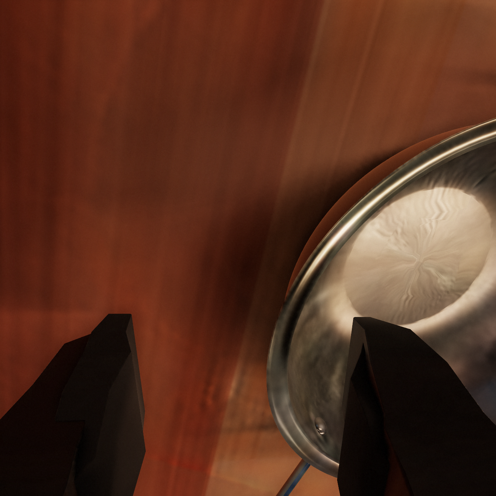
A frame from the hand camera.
Input: how far ahead along the gripper direction is the point at (x=281, y=85)
Measure in inches. Round it. Return JSON.
Output: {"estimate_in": 1}
Input: Relative to my fingertips, how far to the side is the point at (x=128, y=176), in inches? Round it. Return JSON. Positive means right.
Output: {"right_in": -1}
Input: Under 1 inch from my fingertips to the point at (x=486, y=281)? Return JSON.
Output: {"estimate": false}
